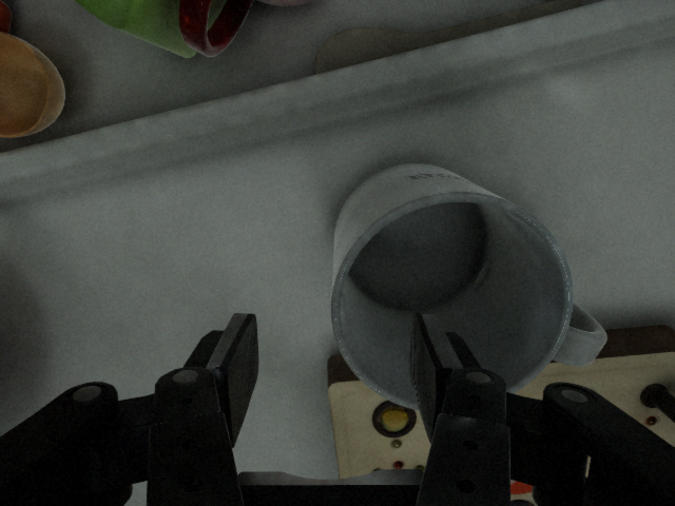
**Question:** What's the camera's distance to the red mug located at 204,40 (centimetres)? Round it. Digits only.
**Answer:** 18

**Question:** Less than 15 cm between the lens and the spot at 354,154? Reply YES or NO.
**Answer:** NO.

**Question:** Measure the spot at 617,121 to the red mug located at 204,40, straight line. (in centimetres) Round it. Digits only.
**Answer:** 20

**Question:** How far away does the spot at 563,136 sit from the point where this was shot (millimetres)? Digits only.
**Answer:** 239

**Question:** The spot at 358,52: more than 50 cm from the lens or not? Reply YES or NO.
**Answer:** NO.

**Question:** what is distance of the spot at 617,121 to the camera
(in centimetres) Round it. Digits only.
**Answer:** 24

